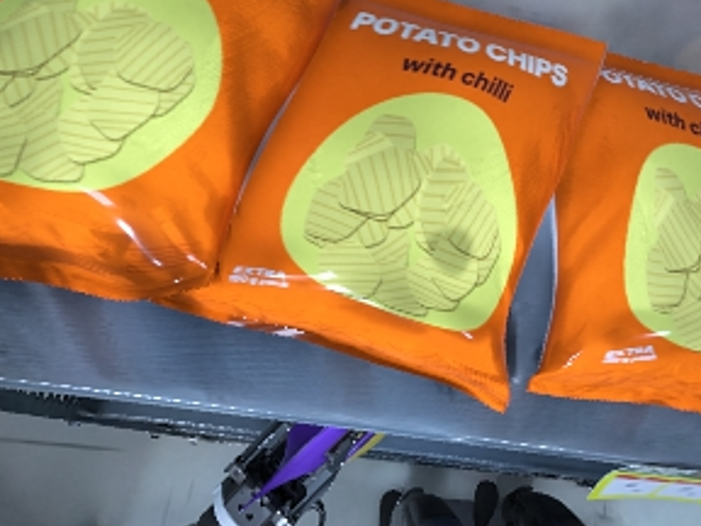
What's the as-the-crow-flies distance from the orange chips bag at [687, 291] to the price card at [653, 485] (mm)? Answer in JSON.
Answer: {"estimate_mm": 166}
Between the point at [164, 410] and the point at [91, 8], what's the distance (mm)? Answer in JSON.
Answer: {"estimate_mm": 512}
In this photo, does the orange chips bag at [687, 291] lie less than 500 mm from the point the shot was taken from? Answer in JSON.
Answer: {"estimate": true}
In three-dimensional space, how far apart are the point at [546, 8] and the point at [96, 405] (mm)? Answer in JSON.
Answer: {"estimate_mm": 687}
depth of the price card at [653, 485]
I need it in mm. Answer in JSON.
Answer: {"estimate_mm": 355}
Looking from the camera, how much further away is the point at [546, 8] than the point at [91, 8] (mm)? Answer in JSON.
Answer: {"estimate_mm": 169}
